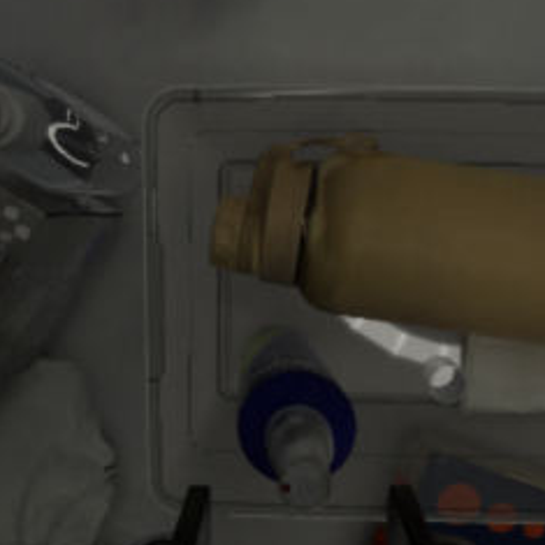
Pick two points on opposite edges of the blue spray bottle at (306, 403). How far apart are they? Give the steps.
Physical size: about 4.9 cm
Opposite edges: (237, 403), (349, 403)
Apparent size = 349 - 237 = 112 px
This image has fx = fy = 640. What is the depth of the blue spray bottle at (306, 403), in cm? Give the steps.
Distance = focal length * physical size / apparent size = 640 * 4.9 / 112 = 28.0 cm
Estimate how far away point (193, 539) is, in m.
0.168
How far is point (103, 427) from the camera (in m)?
0.422
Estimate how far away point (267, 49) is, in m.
0.387
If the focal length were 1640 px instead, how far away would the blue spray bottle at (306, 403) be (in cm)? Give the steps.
Distance = focal length * physical size / apparent size = 1640 * 4.9 / 112 = 71.8 cm
